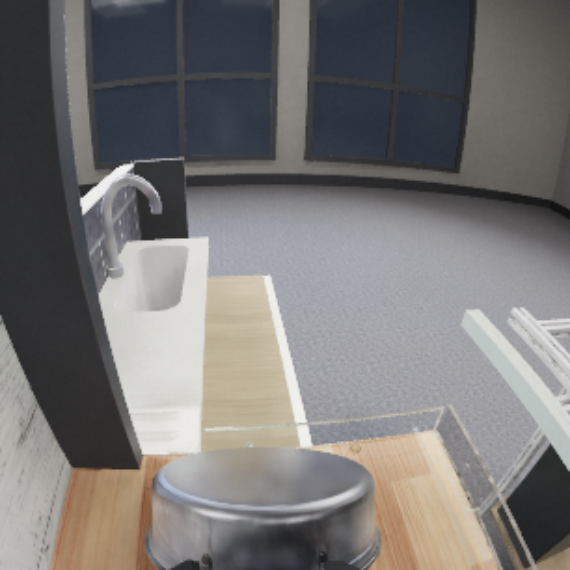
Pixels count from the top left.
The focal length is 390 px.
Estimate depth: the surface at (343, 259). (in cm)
The surface at (343, 259) sits about 195.8 centimeters away.
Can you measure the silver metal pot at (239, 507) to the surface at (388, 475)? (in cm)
Best guess: 15.0 centimeters.
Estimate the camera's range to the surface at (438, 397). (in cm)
It's roughly 110.6 centimeters from the lens.
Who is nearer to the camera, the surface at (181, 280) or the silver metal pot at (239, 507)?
The silver metal pot at (239, 507), it seems.
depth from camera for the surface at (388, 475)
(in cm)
Estimated at 21.6 centimeters.
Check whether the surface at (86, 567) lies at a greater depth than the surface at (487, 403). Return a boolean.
false
